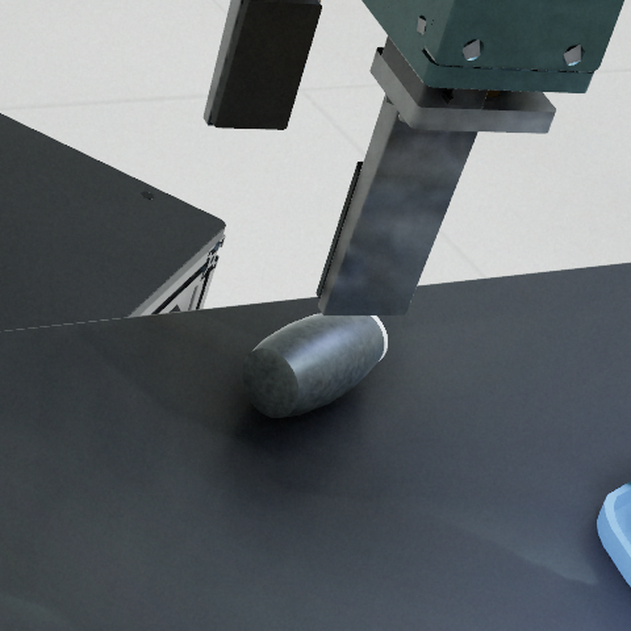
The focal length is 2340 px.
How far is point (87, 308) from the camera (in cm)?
152.5
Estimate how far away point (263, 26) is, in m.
0.641
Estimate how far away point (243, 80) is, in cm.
64.9
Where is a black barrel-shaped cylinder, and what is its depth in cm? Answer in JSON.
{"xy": [317, 373], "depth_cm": 68.9}
